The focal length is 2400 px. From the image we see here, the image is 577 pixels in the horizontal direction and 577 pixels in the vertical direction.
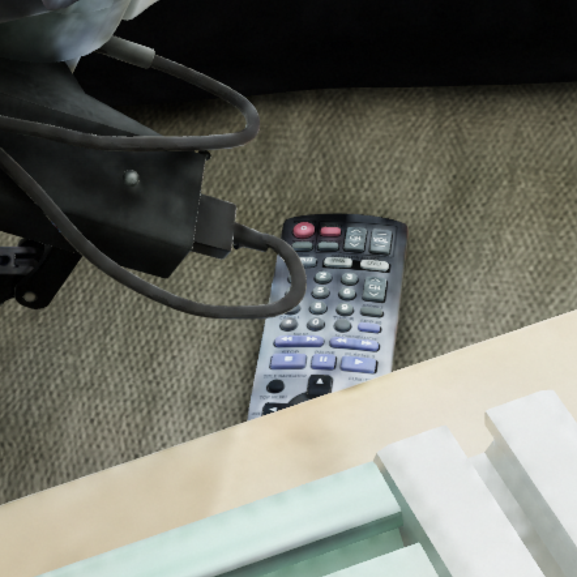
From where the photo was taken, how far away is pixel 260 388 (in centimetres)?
88.5

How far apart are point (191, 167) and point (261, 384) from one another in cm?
15.5

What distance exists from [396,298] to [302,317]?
38 millimetres

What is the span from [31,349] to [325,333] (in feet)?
0.376

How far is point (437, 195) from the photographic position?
971mm

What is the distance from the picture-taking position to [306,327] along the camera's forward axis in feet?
2.978

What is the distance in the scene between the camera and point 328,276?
927mm

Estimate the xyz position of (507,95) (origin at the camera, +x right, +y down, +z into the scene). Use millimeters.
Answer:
(93, -82, 1013)

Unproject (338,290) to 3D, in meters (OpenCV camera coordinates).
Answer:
(0.019, 0.001, 0.922)

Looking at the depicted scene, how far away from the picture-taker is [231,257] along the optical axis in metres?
0.956

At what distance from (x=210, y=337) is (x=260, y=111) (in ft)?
0.421

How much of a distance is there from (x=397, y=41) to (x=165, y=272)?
26.6 centimetres

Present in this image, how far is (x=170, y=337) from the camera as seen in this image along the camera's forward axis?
0.925 m

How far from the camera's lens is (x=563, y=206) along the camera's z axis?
37.79 inches

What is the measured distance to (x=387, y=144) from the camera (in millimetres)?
990

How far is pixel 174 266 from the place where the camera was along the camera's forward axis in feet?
2.460

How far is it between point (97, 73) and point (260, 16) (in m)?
0.075

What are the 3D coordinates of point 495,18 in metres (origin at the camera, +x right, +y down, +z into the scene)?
(0.085, -0.111, 0.980)
